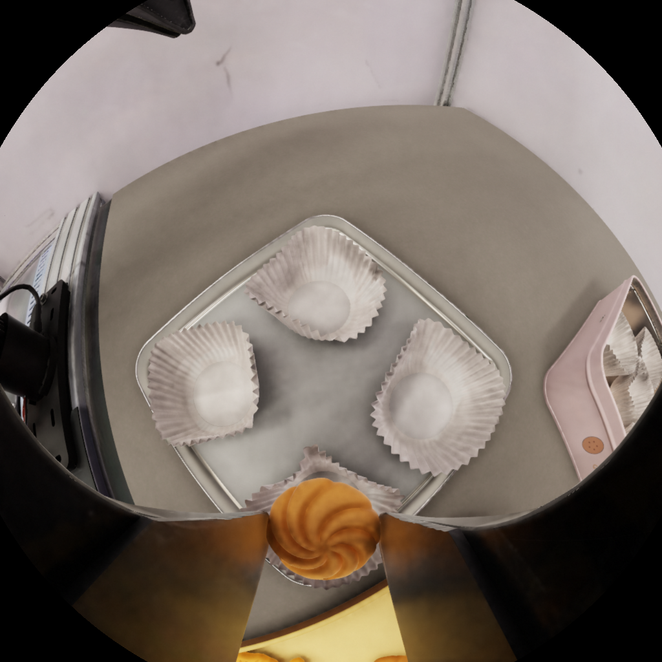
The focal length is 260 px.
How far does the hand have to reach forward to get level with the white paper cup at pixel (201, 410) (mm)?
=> 62
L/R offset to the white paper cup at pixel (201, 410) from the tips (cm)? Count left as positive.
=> +7.5
